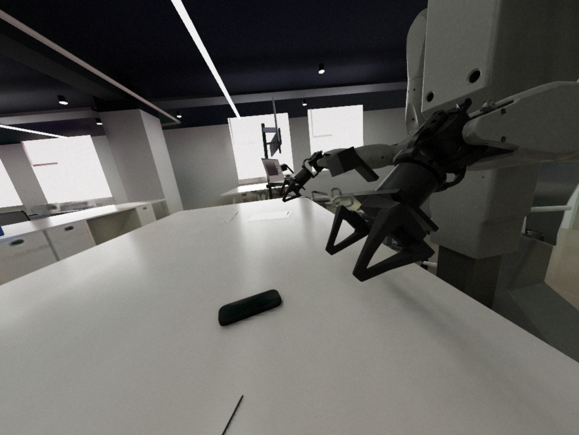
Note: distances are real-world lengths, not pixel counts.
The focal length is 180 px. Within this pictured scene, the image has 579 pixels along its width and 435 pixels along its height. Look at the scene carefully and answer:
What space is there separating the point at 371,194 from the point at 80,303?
665mm

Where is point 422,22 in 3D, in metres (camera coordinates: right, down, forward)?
(0.462, -0.679, 0.622)

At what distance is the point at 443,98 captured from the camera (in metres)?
0.515

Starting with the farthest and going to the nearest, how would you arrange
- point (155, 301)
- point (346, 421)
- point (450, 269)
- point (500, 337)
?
point (450, 269) → point (155, 301) → point (500, 337) → point (346, 421)

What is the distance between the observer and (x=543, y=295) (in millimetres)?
639

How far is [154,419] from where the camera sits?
191 mm

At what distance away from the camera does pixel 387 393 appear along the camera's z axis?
0.623ft

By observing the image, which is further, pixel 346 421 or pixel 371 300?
pixel 371 300

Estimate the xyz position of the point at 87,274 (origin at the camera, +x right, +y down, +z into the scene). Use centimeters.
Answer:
(-63.8, 18.1, 56.3)

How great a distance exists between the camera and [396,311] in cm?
29.1

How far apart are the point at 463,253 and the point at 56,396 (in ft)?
3.076

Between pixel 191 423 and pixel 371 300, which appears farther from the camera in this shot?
pixel 371 300

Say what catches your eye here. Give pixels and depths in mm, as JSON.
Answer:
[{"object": "thin rectangular sheet", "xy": [281, 215], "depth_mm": 1035}]

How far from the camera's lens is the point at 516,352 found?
213 mm

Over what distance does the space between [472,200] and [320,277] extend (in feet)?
1.733

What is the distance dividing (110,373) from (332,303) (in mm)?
339

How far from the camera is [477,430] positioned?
158mm

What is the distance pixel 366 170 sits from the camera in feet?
0.741
